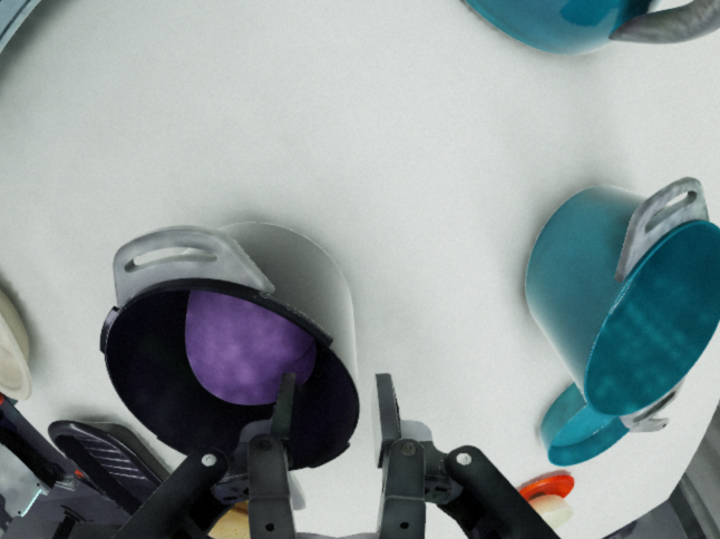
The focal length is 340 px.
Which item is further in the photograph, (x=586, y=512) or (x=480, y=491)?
(x=586, y=512)

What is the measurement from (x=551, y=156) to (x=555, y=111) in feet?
0.084

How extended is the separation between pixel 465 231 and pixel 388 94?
0.084m

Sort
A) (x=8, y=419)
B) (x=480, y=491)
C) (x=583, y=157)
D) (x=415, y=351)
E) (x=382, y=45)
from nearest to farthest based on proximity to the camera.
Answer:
(x=480, y=491) < (x=382, y=45) < (x=583, y=157) < (x=415, y=351) < (x=8, y=419)

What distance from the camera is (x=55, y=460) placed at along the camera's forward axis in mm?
372

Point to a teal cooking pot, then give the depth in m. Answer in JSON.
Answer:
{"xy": [630, 292], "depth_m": 0.197}

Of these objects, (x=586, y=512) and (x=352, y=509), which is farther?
(x=586, y=512)

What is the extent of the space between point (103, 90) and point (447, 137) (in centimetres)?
19.7

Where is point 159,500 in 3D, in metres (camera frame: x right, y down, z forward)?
(-0.058, 0.068, 0.072)

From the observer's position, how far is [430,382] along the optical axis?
0.229m

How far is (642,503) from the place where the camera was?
1.393 ft

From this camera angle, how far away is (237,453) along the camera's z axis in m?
0.099

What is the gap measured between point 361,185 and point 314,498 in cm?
31.5

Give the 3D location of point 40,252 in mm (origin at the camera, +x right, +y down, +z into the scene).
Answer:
(-242, -16, 179)

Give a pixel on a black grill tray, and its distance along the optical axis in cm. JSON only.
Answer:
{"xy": [127, 471], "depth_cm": 29.6}

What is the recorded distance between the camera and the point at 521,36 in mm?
129

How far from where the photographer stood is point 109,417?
254 millimetres

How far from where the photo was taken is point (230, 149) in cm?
16.2

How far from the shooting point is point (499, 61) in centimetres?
14.4
